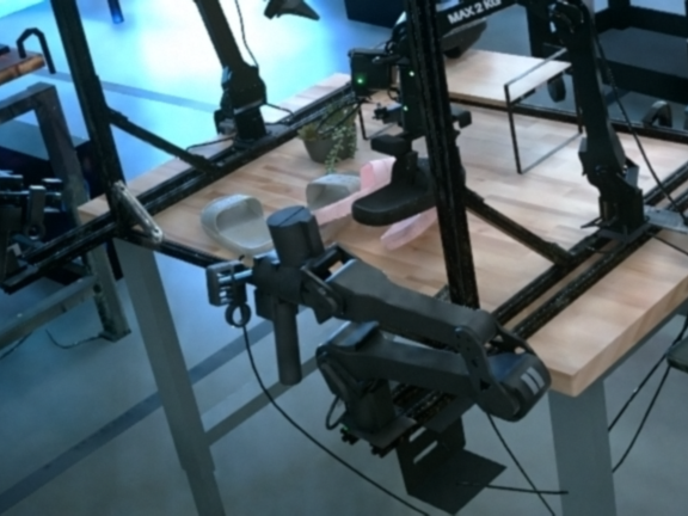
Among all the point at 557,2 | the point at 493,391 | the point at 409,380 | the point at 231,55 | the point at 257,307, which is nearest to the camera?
the point at 493,391

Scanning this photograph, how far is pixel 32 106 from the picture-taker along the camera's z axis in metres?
3.408

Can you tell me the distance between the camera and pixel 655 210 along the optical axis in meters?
2.081

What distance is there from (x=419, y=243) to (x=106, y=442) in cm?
144.9

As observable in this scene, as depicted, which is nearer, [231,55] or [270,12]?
[270,12]

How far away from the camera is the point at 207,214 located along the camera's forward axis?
7.649 feet

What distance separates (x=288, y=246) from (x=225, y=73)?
106.4 centimetres

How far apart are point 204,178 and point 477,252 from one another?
2.228 ft

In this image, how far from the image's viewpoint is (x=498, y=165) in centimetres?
240.3

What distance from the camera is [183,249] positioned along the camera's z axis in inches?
92.06

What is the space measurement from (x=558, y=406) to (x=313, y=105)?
3.722 ft

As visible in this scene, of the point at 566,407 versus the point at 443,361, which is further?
the point at 566,407

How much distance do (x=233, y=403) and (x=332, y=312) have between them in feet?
4.577

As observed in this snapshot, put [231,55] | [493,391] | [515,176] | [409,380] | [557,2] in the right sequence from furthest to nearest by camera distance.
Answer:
[231,55] > [515,176] > [557,2] > [409,380] > [493,391]

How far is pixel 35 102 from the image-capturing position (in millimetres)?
3410

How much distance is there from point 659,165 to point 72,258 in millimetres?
1093

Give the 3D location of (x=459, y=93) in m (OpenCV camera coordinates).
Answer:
(0.216, -0.308, 2.366)

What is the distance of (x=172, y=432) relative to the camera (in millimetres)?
2866

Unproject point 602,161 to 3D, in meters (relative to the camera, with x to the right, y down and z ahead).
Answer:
(0.404, -0.150, 1.967)

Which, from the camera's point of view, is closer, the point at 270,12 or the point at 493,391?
the point at 493,391

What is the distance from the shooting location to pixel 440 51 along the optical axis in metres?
1.668

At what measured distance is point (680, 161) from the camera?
7.480 feet

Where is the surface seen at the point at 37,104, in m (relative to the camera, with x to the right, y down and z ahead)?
(-0.819, -0.410, 3.416)
